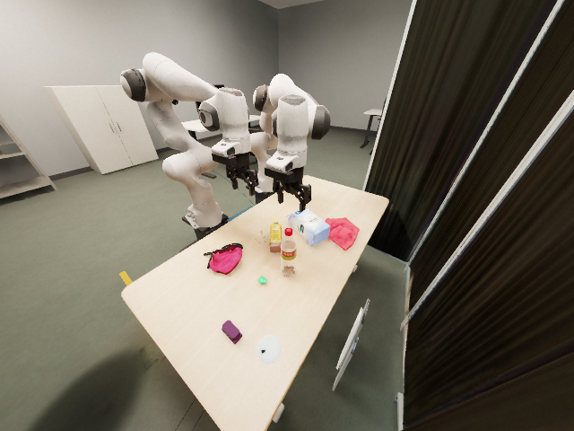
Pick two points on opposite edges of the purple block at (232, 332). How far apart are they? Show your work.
Physical size ≈ 7.0 cm
Opposite edges: (224, 323), (239, 340)
Size in the image = √((239 − 224)² + (340 − 323)²) = 23 px
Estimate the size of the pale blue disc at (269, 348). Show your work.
Physical size ≈ 7.0 cm
Opposite edges: (257, 348), (280, 348)
Size in the image = 280 − 257 = 23 px
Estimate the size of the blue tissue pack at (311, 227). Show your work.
Physical size ≈ 21.5 cm
Opposite edges: (296, 211), (323, 240)
Size in the image = √((323 − 296)² + (240 − 211)²) = 40 px
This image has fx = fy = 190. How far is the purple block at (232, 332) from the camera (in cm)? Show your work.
Depth = focal length × physical size / size in the image = 190 × 7.0 / 23 = 57.8 cm
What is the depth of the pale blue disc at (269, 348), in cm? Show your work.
Depth = focal length × physical size / size in the image = 190 × 7.0 / 23 = 57.8 cm
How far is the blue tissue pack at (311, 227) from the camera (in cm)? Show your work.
Depth = focal length × physical size / size in the image = 190 × 21.5 / 40 = 102.1 cm
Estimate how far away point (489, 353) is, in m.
0.47
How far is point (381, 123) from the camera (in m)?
1.21
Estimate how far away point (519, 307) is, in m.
0.43
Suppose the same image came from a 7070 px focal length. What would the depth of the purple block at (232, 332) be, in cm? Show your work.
Depth = focal length × physical size / size in the image = 7070 × 7.0 / 23 = 2151.7 cm
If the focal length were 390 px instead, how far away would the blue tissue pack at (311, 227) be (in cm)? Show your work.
Depth = focal length × physical size / size in the image = 390 × 21.5 / 40 = 209.6 cm
